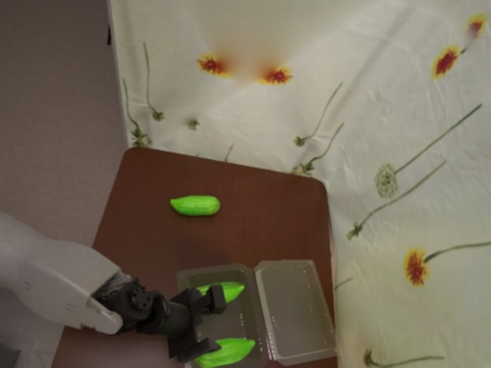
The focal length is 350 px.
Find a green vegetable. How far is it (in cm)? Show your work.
Location: (209, 207)
Opposite edges: (171, 206), (219, 206)
Apparent span = 219 - 171 = 48 px
Real span ≈ 12.2 cm
Depth = focal length · real span / apparent span = 350 · 12.2 / 48 = 89.0 cm
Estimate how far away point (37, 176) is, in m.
1.69
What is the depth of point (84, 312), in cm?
51.4
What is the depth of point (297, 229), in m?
0.96
